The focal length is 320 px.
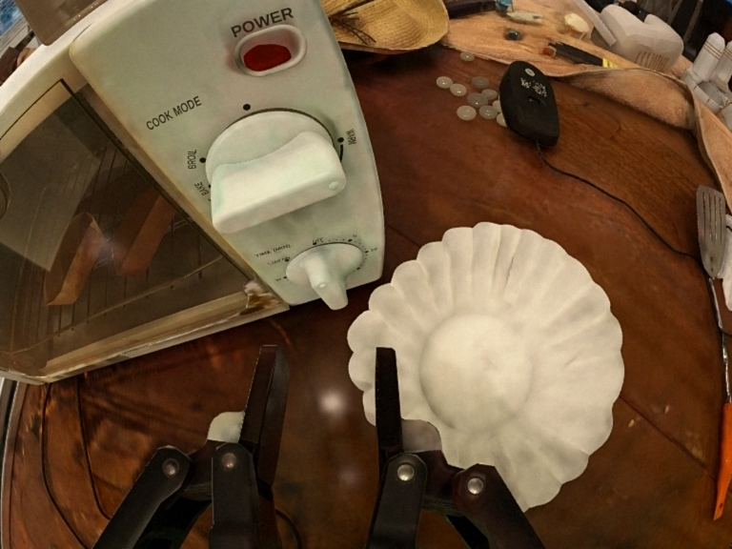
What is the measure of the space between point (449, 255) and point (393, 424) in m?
0.116

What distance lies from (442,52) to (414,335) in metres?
0.347

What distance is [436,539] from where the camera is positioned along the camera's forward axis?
151mm

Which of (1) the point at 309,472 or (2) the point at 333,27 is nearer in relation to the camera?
(1) the point at 309,472

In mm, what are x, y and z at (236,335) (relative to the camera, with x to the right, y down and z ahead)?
(-93, 44, 219)

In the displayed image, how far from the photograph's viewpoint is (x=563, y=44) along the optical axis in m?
0.310

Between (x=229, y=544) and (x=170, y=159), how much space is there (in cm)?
10.3

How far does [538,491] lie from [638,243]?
21.6 cm

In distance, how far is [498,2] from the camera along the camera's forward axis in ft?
1.135

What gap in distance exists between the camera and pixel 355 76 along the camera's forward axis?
12.70 inches

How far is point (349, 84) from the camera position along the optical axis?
0.076 m

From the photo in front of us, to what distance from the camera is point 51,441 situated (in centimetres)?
19.3

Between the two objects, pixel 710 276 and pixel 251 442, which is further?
pixel 710 276

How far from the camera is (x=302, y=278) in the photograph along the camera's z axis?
0.158 metres

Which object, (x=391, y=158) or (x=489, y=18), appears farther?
(x=489, y=18)

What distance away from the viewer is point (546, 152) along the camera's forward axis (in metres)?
0.253

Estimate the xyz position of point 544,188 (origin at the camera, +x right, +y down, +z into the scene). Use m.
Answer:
(0.150, -0.073, 0.238)
